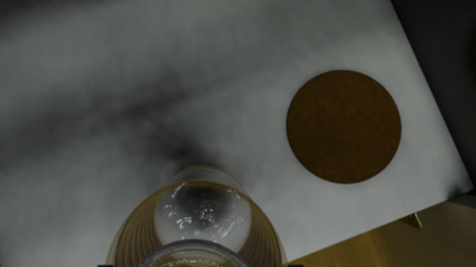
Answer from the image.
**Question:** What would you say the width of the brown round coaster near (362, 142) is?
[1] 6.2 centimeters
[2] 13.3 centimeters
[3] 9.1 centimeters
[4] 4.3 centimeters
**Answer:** [3]

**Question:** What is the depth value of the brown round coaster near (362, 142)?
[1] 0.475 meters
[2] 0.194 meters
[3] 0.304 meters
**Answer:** [3]

